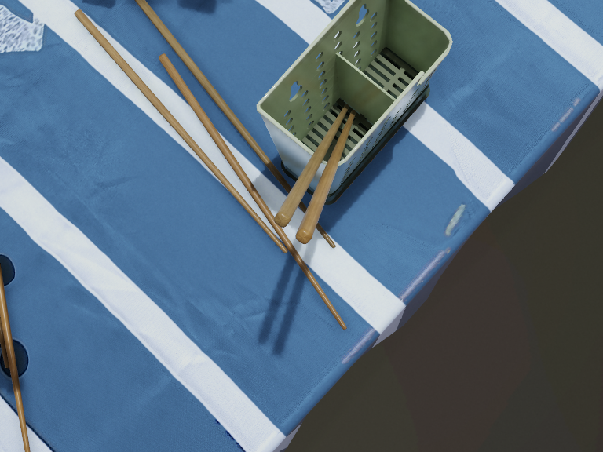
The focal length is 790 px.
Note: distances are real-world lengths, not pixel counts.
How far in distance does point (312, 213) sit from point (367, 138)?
12.7cm

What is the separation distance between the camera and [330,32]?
1.694 ft

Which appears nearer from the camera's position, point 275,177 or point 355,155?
point 355,155

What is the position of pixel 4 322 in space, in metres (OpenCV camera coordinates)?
(-0.234, 0.076, 0.621)

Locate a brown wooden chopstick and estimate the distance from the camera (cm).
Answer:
(267, 162), 63.8 cm

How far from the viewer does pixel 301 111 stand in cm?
57.8

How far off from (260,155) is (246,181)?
0.080 feet

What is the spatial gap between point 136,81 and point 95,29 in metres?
0.058

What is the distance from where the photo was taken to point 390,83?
2.071 feet

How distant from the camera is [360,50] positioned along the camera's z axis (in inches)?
23.44

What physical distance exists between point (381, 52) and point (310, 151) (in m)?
0.190

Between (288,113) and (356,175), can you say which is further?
(356,175)

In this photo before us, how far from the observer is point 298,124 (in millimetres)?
592

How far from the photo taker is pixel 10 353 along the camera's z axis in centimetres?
61.7

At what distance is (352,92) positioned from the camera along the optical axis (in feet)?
1.965

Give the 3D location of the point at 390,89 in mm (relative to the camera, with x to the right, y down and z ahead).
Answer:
(71, -109, 630)

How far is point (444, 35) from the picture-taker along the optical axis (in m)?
0.555

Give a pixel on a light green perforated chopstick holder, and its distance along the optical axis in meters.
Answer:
(408,30), 0.587 meters
